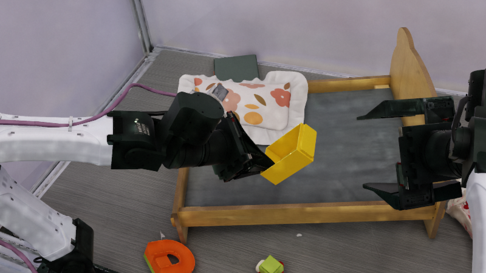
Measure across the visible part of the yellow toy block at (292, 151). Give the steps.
True span ~ 11.5 cm
Edges: (261, 175), (316, 135)
Span in pixels = sqrt((316 - 261)**2 + (175 - 135)**2) = 68 px
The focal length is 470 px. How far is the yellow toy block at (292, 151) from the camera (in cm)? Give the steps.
Distance = focal length * true span / span in pixels = 470 * 11.5 / 68 = 79.5 cm
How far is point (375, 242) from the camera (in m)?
0.918
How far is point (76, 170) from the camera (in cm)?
115.5
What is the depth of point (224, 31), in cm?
142.0
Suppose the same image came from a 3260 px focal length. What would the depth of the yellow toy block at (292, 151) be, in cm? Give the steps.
Distance = focal length * true span / span in pixels = 3260 * 11.5 / 68 = 551.3 cm
